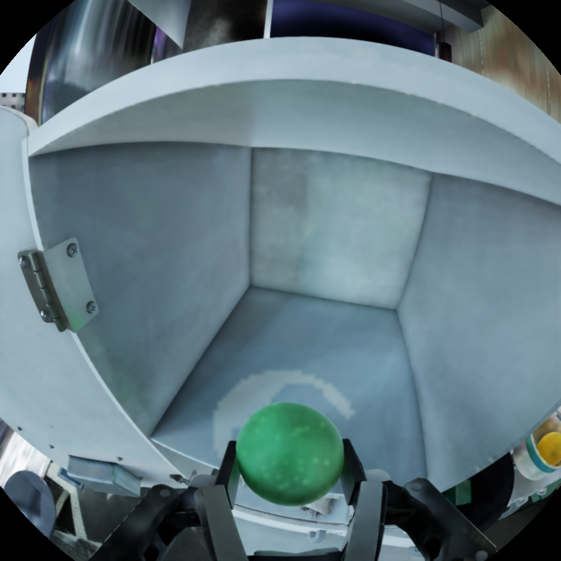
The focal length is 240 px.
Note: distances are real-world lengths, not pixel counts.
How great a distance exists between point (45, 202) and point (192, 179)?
0.125m

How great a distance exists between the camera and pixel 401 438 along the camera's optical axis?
16.3 cm

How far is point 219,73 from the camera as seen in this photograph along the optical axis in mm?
30

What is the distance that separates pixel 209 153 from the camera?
0.189 meters

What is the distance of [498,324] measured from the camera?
0.357ft

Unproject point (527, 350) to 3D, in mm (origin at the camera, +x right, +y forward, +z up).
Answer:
(135, 76, -38)

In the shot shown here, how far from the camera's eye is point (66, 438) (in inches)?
5.82

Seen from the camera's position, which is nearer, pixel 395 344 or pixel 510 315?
pixel 510 315

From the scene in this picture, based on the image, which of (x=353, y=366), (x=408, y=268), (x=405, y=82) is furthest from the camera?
(x=408, y=268)

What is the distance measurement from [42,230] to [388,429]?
0.906 feet

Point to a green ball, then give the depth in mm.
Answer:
(280, 441), 91 mm

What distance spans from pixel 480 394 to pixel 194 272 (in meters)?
0.250

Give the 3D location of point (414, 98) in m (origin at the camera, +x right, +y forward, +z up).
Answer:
(0.022, 0.027, 0.030)

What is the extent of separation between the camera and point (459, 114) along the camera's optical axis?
26mm

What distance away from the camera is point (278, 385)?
0.219 metres

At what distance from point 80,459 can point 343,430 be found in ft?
1.104

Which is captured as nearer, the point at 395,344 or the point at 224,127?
the point at 224,127

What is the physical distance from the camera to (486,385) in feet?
0.345
